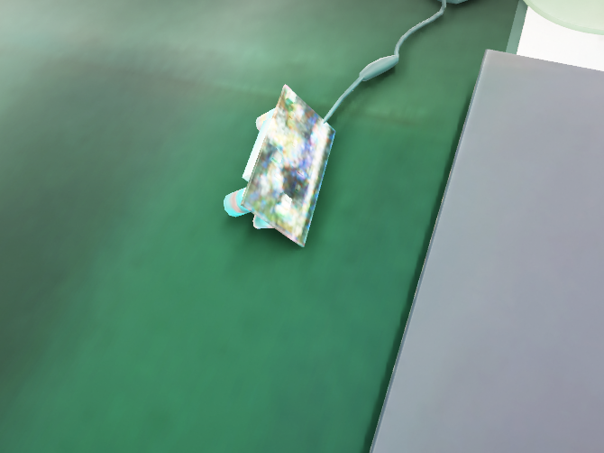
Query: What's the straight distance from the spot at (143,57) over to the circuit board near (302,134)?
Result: 12.6 cm
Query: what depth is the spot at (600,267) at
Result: 14.2 cm
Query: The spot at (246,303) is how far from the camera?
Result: 18.0 cm
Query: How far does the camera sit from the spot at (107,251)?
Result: 20.2 cm
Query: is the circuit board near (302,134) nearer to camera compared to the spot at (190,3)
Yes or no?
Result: Yes
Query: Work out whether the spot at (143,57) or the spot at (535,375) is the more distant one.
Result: The spot at (143,57)
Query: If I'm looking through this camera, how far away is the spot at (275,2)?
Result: 27.2 cm
